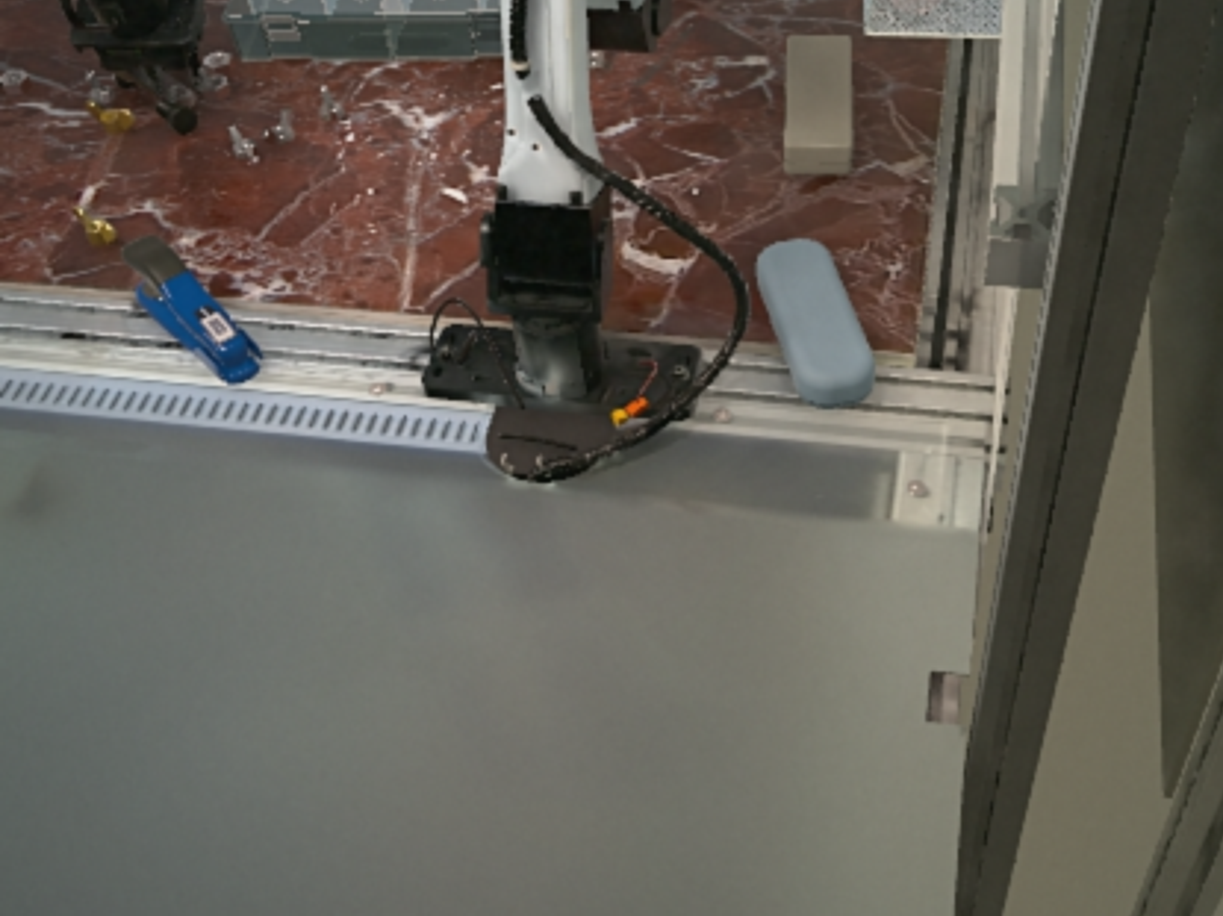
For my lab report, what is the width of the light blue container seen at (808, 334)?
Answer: It measures about 2.4 in.
